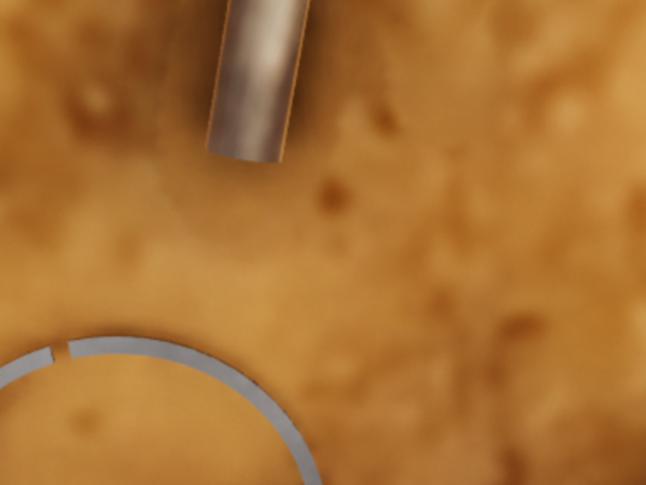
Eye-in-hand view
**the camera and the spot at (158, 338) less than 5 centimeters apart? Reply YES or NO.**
NO.

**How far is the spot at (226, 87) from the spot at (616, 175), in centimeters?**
Approx. 4.7 centimeters.

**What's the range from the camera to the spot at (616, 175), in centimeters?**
Approx. 11.0 centimeters.

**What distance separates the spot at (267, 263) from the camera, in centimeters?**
Approx. 10.9 centimeters.

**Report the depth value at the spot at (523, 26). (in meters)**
Approx. 0.106 meters.

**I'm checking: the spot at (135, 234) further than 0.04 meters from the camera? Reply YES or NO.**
YES.

